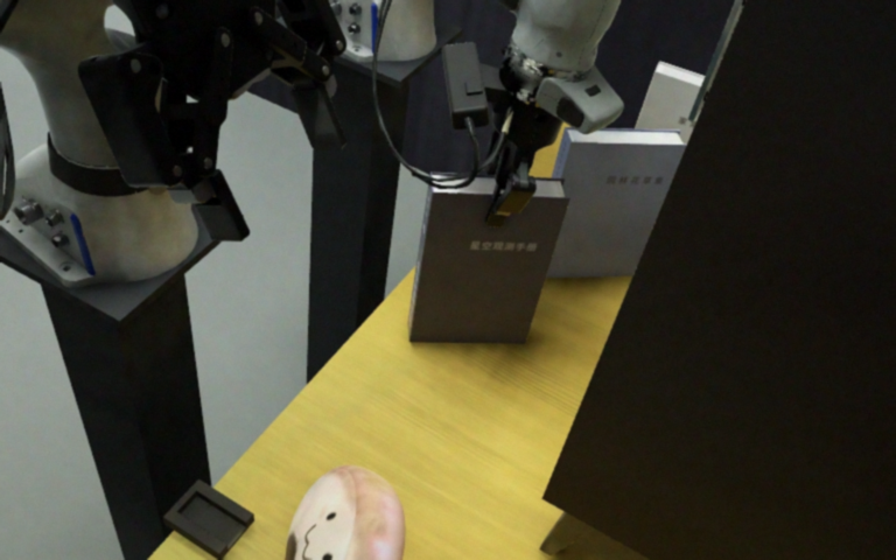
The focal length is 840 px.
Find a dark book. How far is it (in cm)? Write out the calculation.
Location: (449, 288)
Edges: (419, 249), (548, 269)
Apparent size = sqrt((548 - 419)^2 + (269 - 249)^2) = 131 px
Physical size: about 16.7 cm
Depth = focal length * physical size / apparent size = 840 * 16.7 / 131 = 107.1 cm
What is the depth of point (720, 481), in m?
0.72
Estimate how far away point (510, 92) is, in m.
0.86
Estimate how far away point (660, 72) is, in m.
1.25
